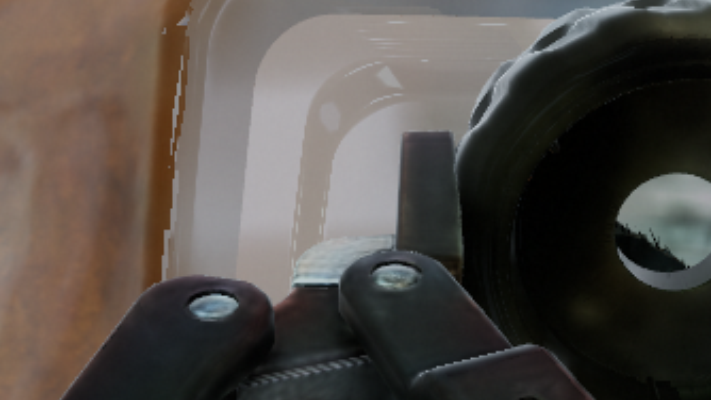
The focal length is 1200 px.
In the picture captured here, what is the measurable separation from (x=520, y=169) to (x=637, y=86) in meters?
0.02

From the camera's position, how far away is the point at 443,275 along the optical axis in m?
0.12

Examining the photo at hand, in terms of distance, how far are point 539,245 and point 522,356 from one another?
0.169 feet

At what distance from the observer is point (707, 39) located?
0.444 feet

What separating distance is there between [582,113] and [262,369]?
0.158 ft

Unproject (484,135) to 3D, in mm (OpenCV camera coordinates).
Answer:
(16, -8, 144)

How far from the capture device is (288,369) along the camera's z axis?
0.12 m

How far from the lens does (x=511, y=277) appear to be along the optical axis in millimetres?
145

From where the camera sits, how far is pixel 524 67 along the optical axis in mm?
144

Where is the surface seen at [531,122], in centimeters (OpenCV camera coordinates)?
(2.1, -0.9, 14.0)

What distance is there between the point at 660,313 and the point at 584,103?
33 millimetres

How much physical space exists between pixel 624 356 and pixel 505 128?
37mm

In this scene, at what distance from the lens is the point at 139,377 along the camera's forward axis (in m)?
0.11

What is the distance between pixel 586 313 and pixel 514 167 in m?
0.03

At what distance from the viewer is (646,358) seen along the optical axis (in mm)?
155

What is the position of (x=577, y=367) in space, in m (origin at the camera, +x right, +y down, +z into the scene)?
(0.028, 0.021, 0.153)

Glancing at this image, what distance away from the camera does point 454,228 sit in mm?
138

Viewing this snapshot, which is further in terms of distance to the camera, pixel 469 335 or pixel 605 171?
pixel 605 171

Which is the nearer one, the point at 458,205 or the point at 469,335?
the point at 469,335

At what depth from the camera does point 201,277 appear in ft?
0.41
